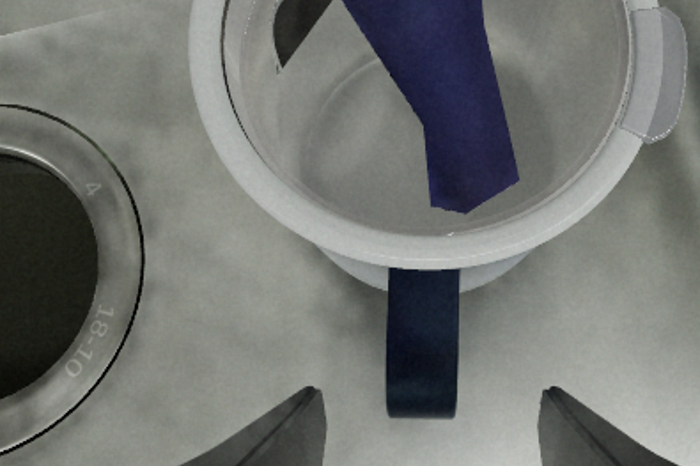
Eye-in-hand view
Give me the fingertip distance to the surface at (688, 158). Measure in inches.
Approximately 6.1 inches.

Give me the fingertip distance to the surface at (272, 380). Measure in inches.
Approximately 4.6 inches.

